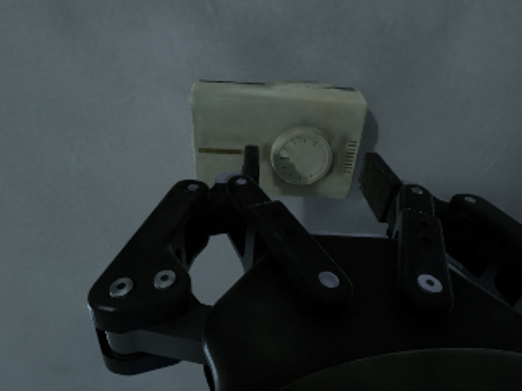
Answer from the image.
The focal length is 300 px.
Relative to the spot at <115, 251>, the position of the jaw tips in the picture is higher.
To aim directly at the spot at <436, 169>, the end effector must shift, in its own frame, down.
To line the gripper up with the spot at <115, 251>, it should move 6.6 inches left and 5.2 inches down.
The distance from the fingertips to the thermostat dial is 0.7 inches.
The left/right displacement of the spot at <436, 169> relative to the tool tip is 4.7 inches right.
